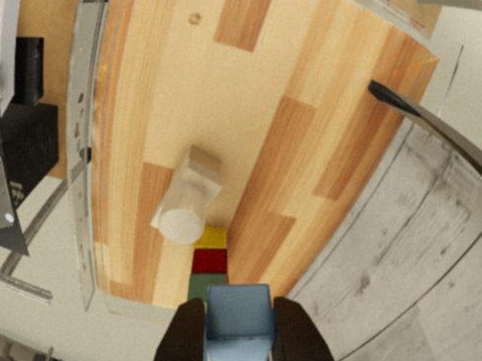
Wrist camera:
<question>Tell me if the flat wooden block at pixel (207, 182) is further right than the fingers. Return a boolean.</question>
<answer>False</answer>
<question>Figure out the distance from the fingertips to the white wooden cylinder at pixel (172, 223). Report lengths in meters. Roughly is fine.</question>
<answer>About 0.07 meters.</answer>
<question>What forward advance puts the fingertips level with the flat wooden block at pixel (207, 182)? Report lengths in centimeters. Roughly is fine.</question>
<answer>Still 8 centimeters.</answer>
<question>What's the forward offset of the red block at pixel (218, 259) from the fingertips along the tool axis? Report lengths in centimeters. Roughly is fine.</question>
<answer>Roughly 10 centimeters.</answer>
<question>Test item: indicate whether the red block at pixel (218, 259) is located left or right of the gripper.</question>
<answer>For the red block at pixel (218, 259), it's left.</answer>
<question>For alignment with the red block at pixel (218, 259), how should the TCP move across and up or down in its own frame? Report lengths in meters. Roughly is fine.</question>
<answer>Move the gripper 0.01 meters to the left and 0.05 meters down.</answer>
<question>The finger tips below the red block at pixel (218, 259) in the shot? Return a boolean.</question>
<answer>True.</answer>
